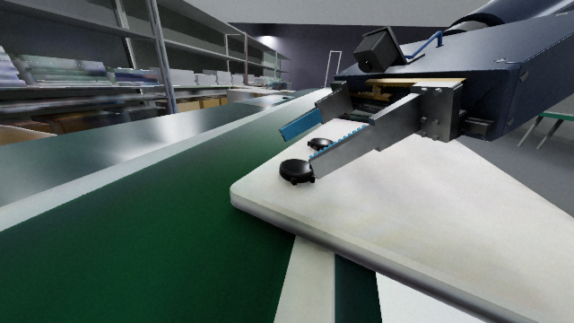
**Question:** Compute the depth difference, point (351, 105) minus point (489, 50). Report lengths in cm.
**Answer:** Around 9.8 cm

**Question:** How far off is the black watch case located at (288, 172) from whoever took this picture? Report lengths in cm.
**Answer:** Around 19.3 cm

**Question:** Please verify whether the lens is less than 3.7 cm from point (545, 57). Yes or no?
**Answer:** No

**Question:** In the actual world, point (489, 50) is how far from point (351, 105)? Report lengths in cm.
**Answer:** Around 10.8 cm

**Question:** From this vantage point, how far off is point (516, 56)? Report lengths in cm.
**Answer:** Around 8.5 cm

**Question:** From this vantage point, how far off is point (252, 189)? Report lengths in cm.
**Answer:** Around 18.2 cm

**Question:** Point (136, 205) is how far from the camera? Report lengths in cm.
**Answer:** Around 19.6 cm

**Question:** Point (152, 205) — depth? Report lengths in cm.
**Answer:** Around 19.6 cm

